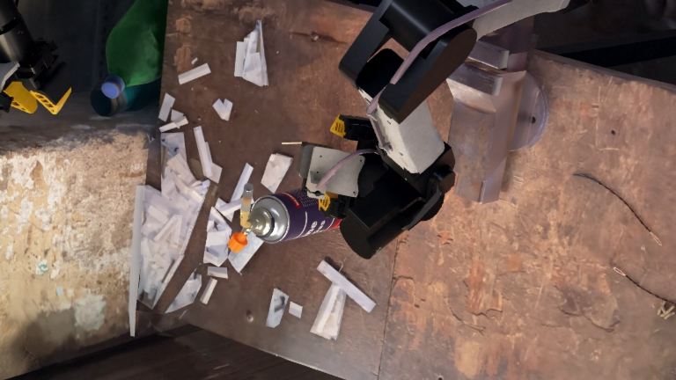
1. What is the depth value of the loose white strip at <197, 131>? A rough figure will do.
2.6 metres
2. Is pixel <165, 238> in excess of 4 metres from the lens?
no
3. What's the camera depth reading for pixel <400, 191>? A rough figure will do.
2.1 metres
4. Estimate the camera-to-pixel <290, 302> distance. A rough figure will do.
2.5 metres
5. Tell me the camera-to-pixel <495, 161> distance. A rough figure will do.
2.3 metres
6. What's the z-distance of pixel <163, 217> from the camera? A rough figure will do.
2.6 metres
